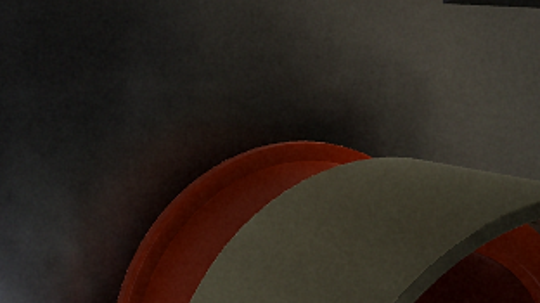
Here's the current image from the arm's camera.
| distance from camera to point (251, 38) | 15.7 centimetres |
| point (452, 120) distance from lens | 18.2 centimetres |
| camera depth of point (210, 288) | 11.9 centimetres |
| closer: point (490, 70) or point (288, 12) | point (288, 12) |
